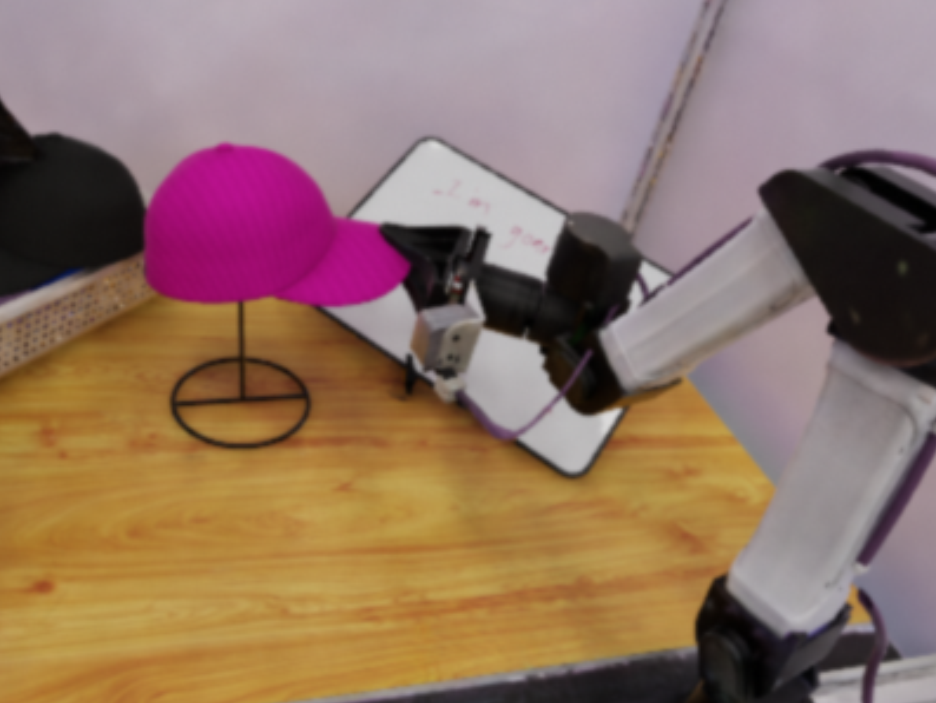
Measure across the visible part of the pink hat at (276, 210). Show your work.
True size ≈ 13.3 cm
Opposite edges: (275, 299), (278, 153)
Size in pixels = sqrt((278 - 275)^2 + (299 - 153)^2) = 146 px
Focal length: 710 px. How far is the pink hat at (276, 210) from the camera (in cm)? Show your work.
Distance = focal length * true size / size in pixels = 710 * 13.3 / 146 = 64.7 cm
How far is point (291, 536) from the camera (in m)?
0.635
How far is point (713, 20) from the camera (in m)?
1.005
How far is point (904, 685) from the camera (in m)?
0.640
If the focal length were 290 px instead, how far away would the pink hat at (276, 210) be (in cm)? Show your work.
Distance = focal length * true size / size in pixels = 290 * 13.3 / 146 = 26.4 cm
